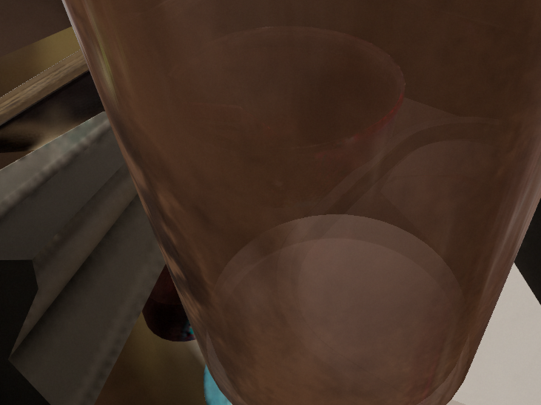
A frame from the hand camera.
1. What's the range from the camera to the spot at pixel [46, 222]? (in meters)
0.063 m
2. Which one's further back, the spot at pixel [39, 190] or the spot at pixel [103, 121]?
the spot at pixel [103, 121]
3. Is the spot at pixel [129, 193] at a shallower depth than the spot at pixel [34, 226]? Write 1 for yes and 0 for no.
0
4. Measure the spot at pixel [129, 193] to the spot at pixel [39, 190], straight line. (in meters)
0.018 m
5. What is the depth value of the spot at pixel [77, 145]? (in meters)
0.087 m
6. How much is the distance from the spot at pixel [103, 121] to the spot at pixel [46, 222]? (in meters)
0.039 m
